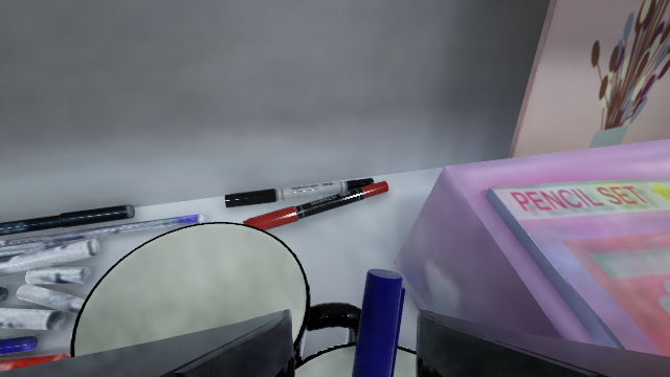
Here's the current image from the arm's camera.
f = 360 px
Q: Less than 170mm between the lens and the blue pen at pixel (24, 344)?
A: No
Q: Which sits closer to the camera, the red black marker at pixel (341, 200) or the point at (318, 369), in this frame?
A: The point at (318, 369)
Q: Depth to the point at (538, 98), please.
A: 242mm
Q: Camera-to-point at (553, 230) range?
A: 179mm
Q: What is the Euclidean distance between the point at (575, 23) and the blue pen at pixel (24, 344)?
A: 384mm
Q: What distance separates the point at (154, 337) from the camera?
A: 193mm
